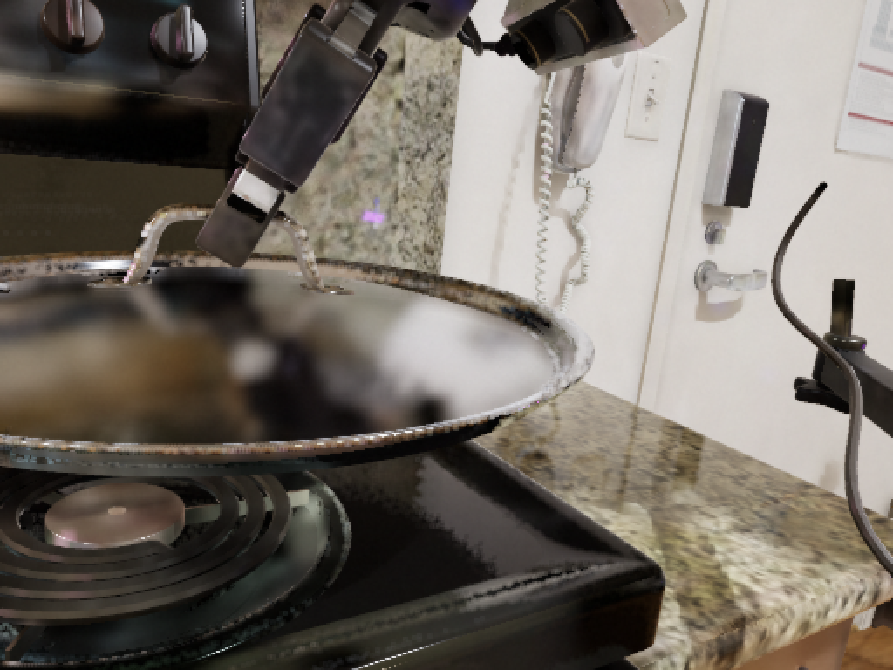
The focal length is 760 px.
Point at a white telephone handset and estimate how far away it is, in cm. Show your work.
Pixel: (597, 107)
Opposite edges: (577, 104), (612, 113)
Size in the image = sqrt((612 - 577)^2 + (113 - 104)^2) = 36 px
True size ≈ 4.5 cm
Distance from the camera = focal length * true size / size in the image = 760 * 4.5 / 36 = 95.0 cm
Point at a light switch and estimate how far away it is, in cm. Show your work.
Pixel: (639, 110)
Opposite edges: (641, 139), (655, 54)
Size in the image = sqrt((655 - 641)^2 + (139 - 54)^2) = 86 px
True size ≈ 11.5 cm
Distance from the camera = focal length * true size / size in the image = 760 * 11.5 / 86 = 101.6 cm
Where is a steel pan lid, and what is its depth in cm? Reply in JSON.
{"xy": [215, 363], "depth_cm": 24.5}
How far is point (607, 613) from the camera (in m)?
0.280
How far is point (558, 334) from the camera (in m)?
0.353
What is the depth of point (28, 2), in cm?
57.5
